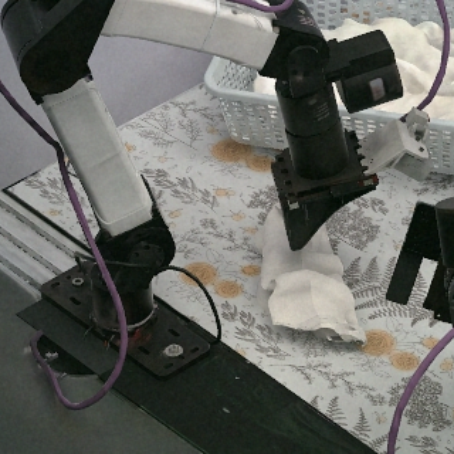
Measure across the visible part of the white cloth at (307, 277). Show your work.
Real span ≈ 9.7 cm
Opposite edges: (255, 295), (343, 266)
Span in pixels = √((343 − 255)² + (295 − 266)²) = 93 px
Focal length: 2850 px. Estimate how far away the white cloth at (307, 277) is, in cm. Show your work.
Depth = focal length × real span / span in pixels = 2850 × 9.7 / 93 = 297.3 cm
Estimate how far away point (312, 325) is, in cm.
290.0
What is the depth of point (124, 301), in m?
2.889
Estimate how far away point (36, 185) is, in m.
3.133
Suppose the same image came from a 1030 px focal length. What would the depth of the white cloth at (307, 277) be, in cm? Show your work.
Depth = focal length × real span / span in pixels = 1030 × 9.7 / 93 = 107.4 cm
